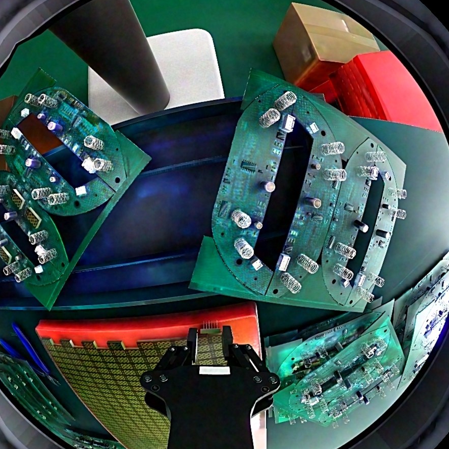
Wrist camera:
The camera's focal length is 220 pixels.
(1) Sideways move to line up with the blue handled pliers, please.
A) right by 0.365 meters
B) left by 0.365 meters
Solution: B
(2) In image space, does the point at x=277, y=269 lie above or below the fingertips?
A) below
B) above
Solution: B
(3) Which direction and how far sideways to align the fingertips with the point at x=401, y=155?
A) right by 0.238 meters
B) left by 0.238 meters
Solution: A
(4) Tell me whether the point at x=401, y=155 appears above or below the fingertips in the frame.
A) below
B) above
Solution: B
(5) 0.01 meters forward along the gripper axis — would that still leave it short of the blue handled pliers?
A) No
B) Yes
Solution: B
